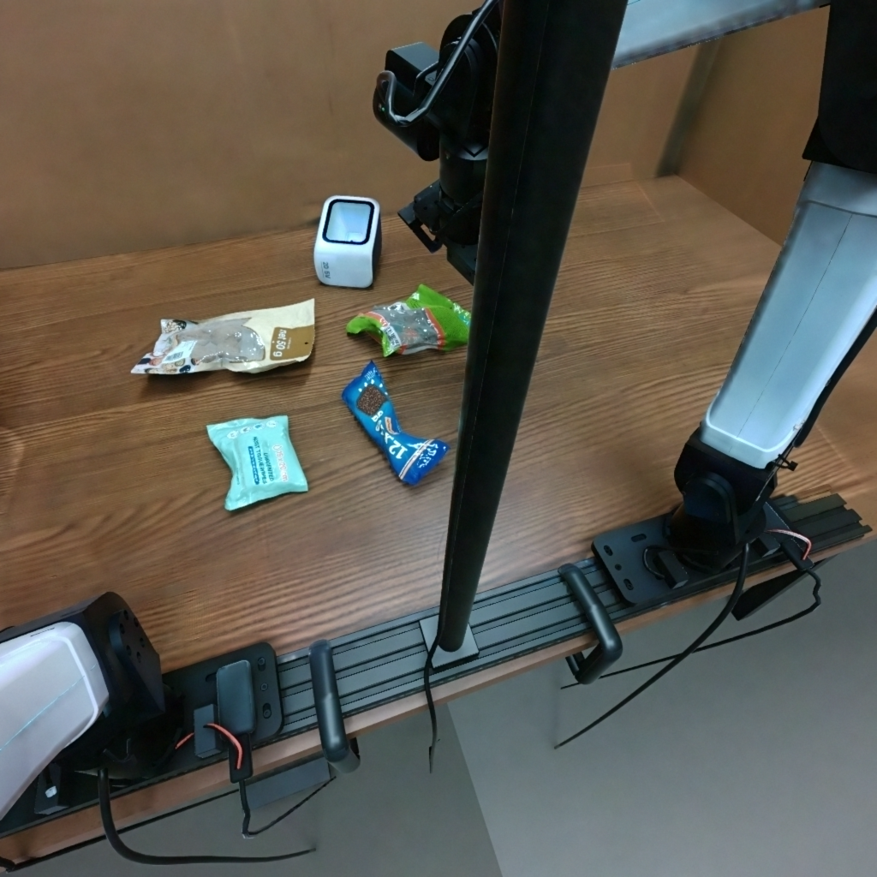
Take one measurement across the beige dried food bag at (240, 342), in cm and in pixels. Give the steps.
Actual size ~ 21.5 cm
Opposite edges: (145, 355), (314, 332)
Apparent size = sqrt((314 - 145)**2 + (355 - 332)**2) = 171 px
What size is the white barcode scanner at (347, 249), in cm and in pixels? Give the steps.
Actual size ~ 14.0 cm
Opposite edges: (345, 285), (352, 197)
Apparent size = sqrt((352 - 345)**2 + (285 - 197)**2) = 88 px
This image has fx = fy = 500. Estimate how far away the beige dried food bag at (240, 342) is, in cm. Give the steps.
Distance = focal length * actual size / apparent size = 500 * 21.5 / 171 = 62.9 cm
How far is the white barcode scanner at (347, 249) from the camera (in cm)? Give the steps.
Distance = focal length * actual size / apparent size = 500 * 14.0 / 88 = 79.5 cm
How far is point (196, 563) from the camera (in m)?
0.49
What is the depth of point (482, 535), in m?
0.25
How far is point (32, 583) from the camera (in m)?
0.48
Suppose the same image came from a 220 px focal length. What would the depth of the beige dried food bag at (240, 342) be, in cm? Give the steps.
Distance = focal length * actual size / apparent size = 220 * 21.5 / 171 = 27.7 cm
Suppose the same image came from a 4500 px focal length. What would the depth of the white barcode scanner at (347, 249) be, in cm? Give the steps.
Distance = focal length * actual size / apparent size = 4500 * 14.0 / 88 = 715.9 cm
